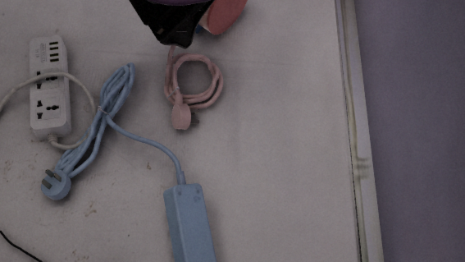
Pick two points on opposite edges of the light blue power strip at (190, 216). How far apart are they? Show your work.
Actual size ≈ 4.9 cm
Edge pixels: (168, 221), (207, 214)
Size in pixels = √((207 − 168)² + (221 − 214)²) = 40 px
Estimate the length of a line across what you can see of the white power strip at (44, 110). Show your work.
Actual size ≈ 5.4 cm
Edge pixels: (30, 111), (70, 109)
Size in pixels = √((70 − 30)² + (111 − 109)²) = 40 px
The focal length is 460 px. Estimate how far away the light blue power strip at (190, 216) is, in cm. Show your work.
Depth = focal length × actual size / size in pixels = 460 × 4.9 / 40 = 56.4 cm
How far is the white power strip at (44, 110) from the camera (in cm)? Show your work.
Depth = focal length × actual size / size in pixels = 460 × 5.4 / 40 = 62.1 cm
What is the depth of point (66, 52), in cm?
72.5
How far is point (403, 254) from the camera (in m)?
0.553
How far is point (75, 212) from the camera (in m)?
0.613
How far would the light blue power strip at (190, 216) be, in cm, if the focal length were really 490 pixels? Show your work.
Depth = focal length × actual size / size in pixels = 490 × 4.9 / 40 = 60.0 cm
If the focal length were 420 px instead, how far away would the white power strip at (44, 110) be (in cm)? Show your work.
Depth = focal length × actual size / size in pixels = 420 × 5.4 / 40 = 56.7 cm
